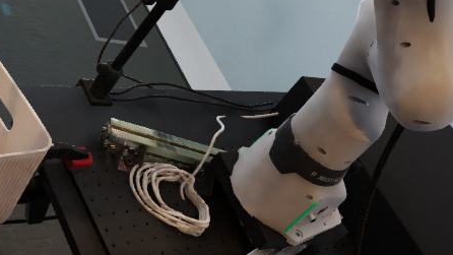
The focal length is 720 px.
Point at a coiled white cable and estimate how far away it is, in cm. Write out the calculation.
Pixel: (202, 205)
Endpoints: (131, 171), (210, 217)
Size in pixels = √((210 - 131)² + (217 - 171)²) = 91 px
Real size ≈ 14.1 cm
Distance = focal length × real size / size in pixels = 720 × 14.1 / 91 = 111.6 cm
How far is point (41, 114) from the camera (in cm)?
112.2
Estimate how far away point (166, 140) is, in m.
1.16
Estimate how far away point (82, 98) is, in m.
1.20
